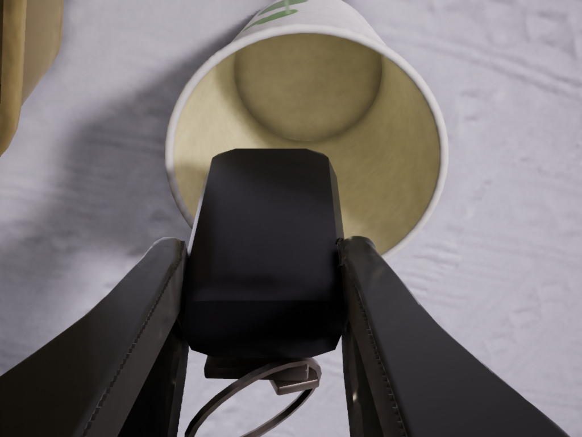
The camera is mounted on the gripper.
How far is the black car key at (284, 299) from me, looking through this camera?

Looks like 0.110 m.

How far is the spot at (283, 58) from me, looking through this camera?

Looks like 0.238 m.

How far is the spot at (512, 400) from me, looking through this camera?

Looks like 0.074 m.

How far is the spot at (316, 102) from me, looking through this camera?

Looks like 0.246 m.

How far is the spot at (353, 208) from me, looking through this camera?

Looks like 0.212 m.

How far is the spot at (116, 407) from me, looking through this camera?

Looks like 0.079 m.

